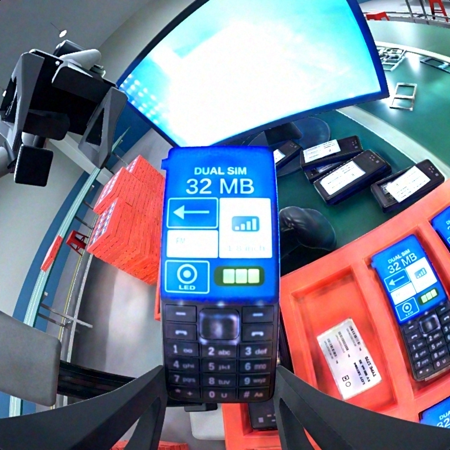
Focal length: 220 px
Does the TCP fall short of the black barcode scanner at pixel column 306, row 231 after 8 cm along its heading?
Yes
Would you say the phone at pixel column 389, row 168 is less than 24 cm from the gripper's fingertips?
No
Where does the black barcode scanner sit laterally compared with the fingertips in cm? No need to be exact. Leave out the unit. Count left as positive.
-9
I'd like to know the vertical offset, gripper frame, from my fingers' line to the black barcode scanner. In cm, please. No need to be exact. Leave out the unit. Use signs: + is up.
5
